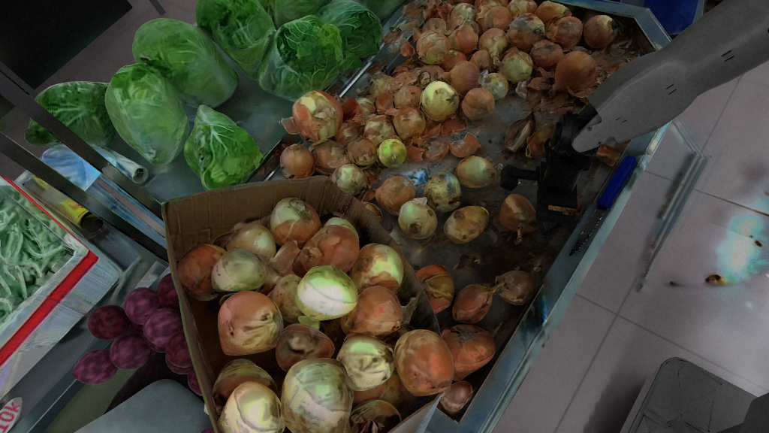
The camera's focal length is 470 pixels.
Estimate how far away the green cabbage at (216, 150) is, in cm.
123.9
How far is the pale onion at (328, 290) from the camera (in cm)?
70.5
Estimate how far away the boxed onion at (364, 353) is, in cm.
69.7
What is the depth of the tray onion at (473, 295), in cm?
94.0
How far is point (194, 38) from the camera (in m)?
1.349
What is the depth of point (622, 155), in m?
1.038
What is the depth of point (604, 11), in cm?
127.2
